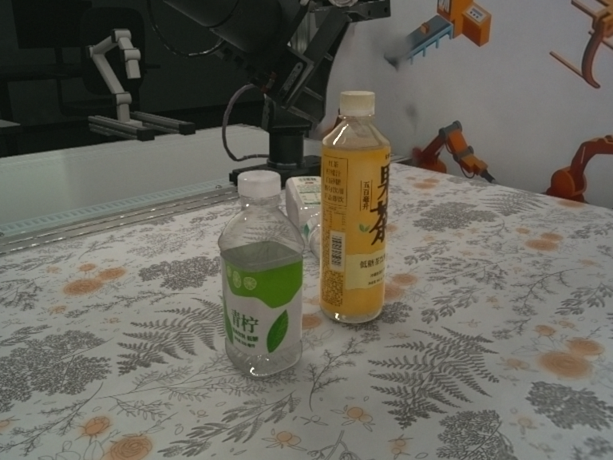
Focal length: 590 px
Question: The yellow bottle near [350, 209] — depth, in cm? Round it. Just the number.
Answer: 52

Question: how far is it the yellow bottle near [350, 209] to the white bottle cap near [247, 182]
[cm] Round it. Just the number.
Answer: 12

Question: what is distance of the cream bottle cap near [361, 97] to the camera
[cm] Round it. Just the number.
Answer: 51

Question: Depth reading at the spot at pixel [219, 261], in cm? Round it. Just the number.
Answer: 71

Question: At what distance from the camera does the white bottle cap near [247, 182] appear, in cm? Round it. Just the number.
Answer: 44

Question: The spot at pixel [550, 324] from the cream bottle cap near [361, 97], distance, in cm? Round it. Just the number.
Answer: 28

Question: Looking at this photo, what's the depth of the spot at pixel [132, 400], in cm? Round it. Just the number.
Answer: 45

